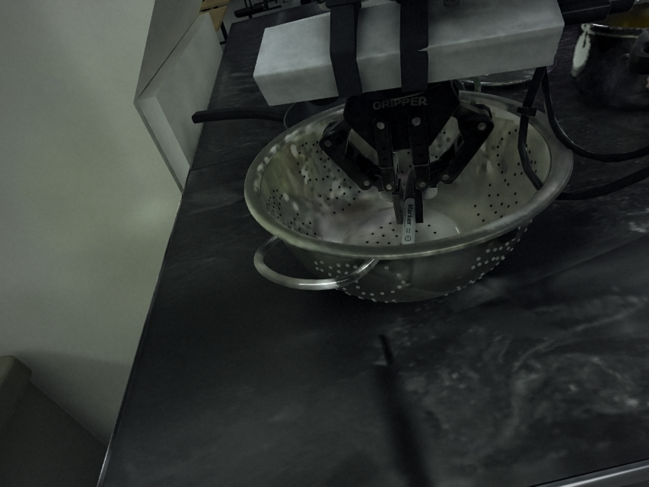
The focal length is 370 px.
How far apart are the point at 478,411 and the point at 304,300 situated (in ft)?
0.554

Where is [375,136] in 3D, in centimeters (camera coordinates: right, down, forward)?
(3.9, -8.1, 28.1)

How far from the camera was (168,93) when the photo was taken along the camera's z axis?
1.964ft

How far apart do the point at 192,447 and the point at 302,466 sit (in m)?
0.084

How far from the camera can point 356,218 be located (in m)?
0.402

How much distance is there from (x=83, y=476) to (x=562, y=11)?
3.953 feet

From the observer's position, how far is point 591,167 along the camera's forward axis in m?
0.410

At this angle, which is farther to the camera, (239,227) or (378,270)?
(239,227)

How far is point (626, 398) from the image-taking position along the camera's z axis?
0.234 m

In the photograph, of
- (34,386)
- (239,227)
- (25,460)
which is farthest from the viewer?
(34,386)

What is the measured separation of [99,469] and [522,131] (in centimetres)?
119.9

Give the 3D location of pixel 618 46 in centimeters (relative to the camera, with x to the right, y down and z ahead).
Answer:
(35.1, -23.6, 44.1)

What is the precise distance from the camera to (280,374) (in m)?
0.298

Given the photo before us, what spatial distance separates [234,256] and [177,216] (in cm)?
14.3

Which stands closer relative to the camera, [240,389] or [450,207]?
[240,389]

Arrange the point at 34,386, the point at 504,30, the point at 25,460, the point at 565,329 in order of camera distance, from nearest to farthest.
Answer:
the point at 504,30 → the point at 565,329 → the point at 25,460 → the point at 34,386

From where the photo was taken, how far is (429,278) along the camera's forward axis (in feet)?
0.788

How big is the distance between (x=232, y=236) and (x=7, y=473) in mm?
718

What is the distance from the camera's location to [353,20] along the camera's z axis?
0.546 feet

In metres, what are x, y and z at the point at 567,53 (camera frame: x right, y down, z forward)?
(0.430, -0.335, 0.654)

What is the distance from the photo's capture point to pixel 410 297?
26.7 cm

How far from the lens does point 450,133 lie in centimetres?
37.7

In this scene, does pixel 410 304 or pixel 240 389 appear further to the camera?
pixel 410 304
